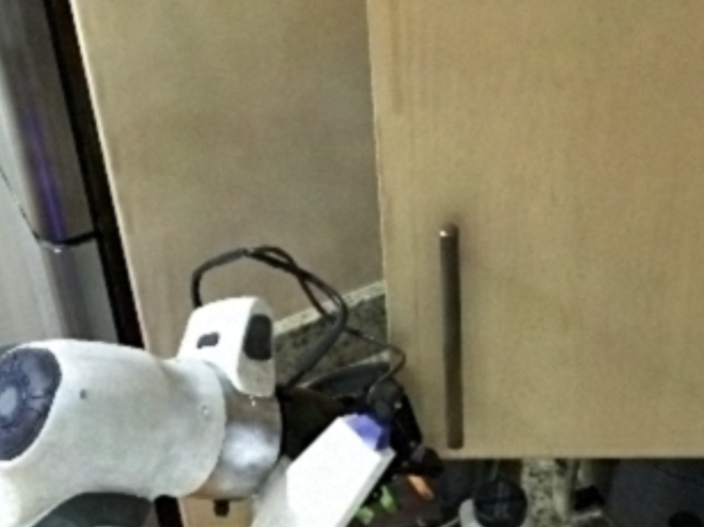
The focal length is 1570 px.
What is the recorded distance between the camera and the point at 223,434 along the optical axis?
95.8 cm

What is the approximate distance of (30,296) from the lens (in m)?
2.043

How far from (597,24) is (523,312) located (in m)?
0.235

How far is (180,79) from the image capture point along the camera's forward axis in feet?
5.428

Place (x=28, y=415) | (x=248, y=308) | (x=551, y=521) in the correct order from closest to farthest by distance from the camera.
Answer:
(x=28, y=415) < (x=248, y=308) < (x=551, y=521)

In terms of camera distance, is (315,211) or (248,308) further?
(315,211)

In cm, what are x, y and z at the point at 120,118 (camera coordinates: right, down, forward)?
(-24.4, -15.4, 164.9)

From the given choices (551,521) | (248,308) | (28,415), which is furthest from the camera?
(551,521)

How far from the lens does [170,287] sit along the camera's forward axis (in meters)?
1.835

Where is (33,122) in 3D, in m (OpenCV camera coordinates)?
(-0.335, -0.148, 1.634)

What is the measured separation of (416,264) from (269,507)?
18.5 cm

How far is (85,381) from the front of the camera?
900 mm

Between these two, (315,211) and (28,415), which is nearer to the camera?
(28,415)

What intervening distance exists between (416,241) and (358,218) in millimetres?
892

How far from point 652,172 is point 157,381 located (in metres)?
0.326

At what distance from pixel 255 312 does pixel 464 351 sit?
0.539 ft

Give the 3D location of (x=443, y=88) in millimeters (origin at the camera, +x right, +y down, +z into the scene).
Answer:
(54, -103, 932)

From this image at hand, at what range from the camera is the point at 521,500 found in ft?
5.455

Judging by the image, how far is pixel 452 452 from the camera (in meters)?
1.166

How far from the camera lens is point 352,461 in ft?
3.098

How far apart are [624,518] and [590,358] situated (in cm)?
72.5

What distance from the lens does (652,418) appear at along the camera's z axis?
3.711 feet
